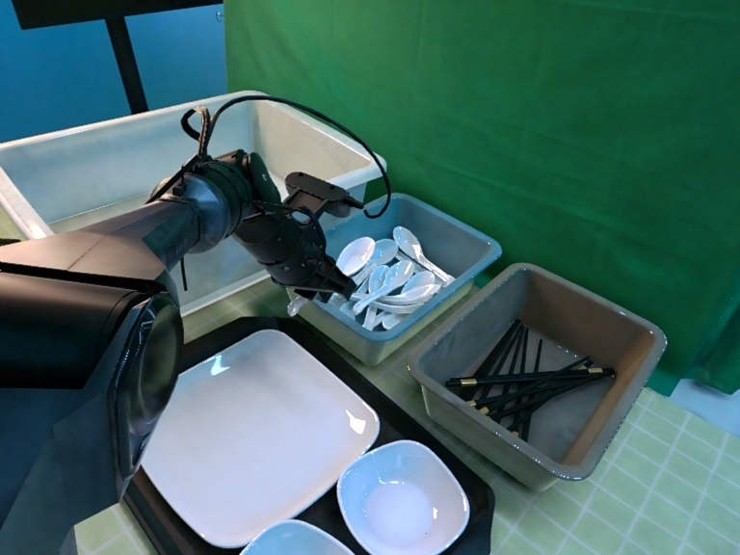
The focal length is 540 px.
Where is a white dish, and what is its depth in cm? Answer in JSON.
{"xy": [422, 510], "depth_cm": 58.5}
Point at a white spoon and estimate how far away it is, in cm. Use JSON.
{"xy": [352, 251], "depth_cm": 72.0}
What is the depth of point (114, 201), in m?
0.995
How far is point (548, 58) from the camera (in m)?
0.697
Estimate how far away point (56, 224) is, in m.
0.934
